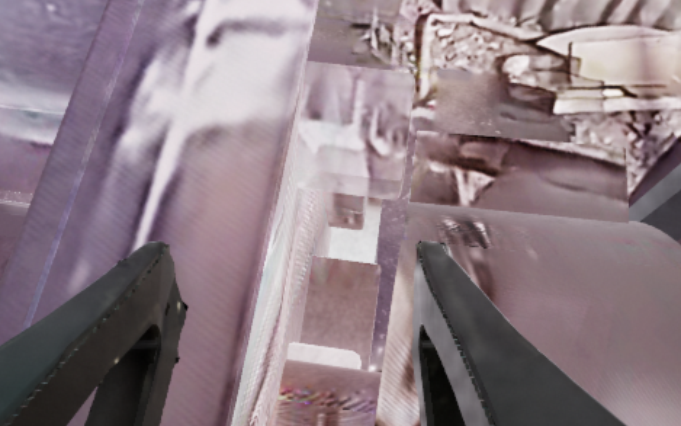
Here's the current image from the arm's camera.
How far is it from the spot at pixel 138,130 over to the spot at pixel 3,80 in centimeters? 37.3 centimetres
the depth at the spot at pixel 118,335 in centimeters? 7.8 centimetres
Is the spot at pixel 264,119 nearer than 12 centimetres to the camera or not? no
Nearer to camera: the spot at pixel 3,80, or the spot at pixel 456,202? the spot at pixel 456,202
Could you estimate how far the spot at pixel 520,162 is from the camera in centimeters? 38.1 centimetres
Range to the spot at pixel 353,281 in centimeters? 56.0 centimetres
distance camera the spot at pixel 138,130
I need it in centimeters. 15.1 centimetres
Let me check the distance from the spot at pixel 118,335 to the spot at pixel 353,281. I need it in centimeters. 48.7 centimetres
